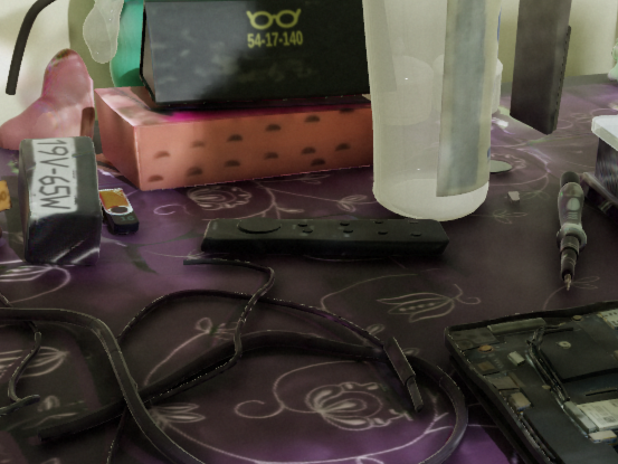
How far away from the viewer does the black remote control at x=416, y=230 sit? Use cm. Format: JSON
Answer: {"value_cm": 67.3}
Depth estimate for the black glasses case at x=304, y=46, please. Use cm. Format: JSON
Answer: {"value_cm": 78.5}
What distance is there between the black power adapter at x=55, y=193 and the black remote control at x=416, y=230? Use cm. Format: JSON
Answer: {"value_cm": 20.4}
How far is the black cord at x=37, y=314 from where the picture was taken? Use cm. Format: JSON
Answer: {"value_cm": 58.3}
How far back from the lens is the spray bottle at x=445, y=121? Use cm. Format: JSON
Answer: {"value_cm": 67.6}
